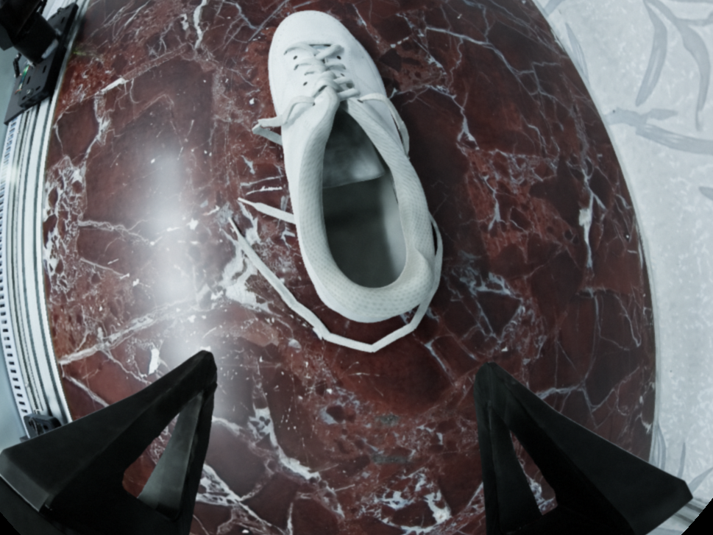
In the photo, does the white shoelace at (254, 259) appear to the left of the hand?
yes
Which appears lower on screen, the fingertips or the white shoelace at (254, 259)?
the fingertips
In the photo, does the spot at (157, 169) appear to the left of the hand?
yes
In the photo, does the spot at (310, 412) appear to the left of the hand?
yes
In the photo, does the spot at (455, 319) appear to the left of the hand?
no
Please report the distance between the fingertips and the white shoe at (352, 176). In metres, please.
0.125
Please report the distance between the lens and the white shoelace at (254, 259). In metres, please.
0.245
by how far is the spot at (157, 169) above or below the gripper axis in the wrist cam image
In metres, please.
up by 0.027
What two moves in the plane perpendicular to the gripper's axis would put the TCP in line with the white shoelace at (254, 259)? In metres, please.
left by 0.080, down by 0.041
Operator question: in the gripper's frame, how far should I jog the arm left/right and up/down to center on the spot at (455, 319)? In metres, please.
right by 0.087, down by 0.089
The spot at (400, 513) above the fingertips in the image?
no
